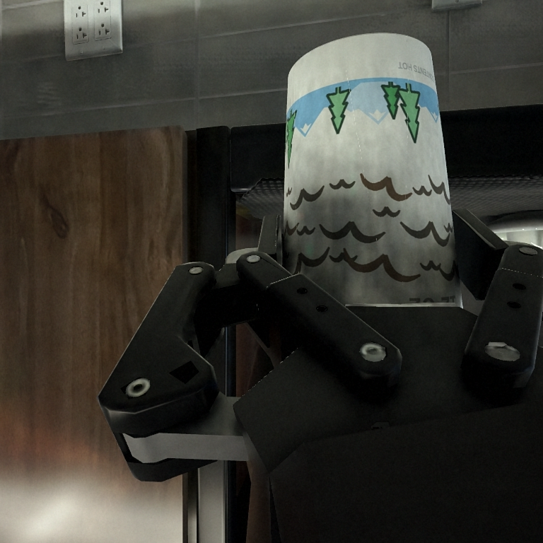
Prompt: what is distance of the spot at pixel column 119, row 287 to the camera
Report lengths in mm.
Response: 282 millimetres

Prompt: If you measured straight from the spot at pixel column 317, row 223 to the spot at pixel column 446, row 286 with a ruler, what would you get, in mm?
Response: 50 millimetres

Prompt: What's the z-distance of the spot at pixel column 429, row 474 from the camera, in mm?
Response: 43 millimetres

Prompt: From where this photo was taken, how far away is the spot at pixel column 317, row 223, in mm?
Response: 133 millimetres

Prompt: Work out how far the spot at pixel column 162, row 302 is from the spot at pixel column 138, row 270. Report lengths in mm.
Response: 188 millimetres

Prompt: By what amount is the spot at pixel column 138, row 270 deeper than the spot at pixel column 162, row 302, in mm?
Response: 175 millimetres

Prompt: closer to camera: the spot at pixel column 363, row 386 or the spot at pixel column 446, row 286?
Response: the spot at pixel column 363, row 386

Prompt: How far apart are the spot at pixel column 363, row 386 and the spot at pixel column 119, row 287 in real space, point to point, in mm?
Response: 248 millimetres

